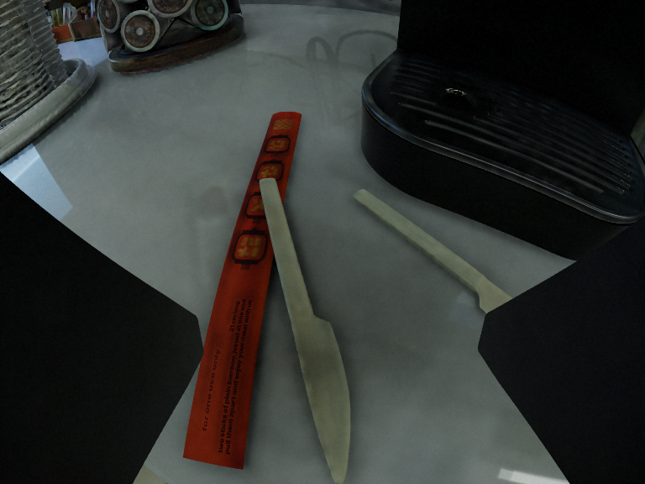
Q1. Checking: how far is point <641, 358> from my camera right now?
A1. 29 millimetres.

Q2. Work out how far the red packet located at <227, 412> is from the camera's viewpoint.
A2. 110 millimetres.

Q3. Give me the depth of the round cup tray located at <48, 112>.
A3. 249 millimetres.

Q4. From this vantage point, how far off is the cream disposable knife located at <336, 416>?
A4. 111 millimetres.

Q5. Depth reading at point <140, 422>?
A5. 48 millimetres.

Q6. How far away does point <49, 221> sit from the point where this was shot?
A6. 31 millimetres.

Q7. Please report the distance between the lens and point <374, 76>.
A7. 195 millimetres.

